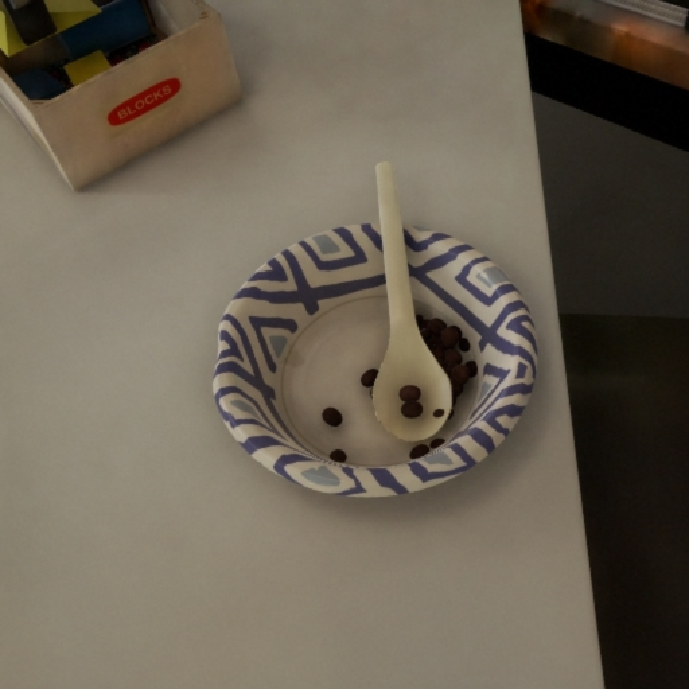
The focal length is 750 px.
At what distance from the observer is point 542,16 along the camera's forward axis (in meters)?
0.578

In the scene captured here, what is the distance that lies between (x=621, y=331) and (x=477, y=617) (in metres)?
0.464

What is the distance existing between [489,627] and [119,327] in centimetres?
24.8

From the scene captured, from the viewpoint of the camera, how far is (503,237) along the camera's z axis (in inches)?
16.57

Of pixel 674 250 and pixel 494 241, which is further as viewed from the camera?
pixel 674 250

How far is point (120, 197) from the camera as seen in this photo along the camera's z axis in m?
0.475

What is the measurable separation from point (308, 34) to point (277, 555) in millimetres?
393

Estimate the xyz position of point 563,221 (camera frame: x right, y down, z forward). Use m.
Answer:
(0.403, -0.227, 1.376)

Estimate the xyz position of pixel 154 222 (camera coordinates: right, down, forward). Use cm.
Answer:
(-11.7, -7.5, 45.9)

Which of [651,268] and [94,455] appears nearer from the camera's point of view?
[94,455]

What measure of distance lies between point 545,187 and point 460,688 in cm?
126.1

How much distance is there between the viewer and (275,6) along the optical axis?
1.903 ft

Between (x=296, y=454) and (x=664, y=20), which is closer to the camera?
(x=296, y=454)

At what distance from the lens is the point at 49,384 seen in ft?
1.306

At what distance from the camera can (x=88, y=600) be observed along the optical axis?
0.329 m

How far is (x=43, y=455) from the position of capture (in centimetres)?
37.3

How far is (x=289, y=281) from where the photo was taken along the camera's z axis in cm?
38.3

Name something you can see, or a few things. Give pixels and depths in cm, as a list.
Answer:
- spoon (400, 362): 36.5 cm
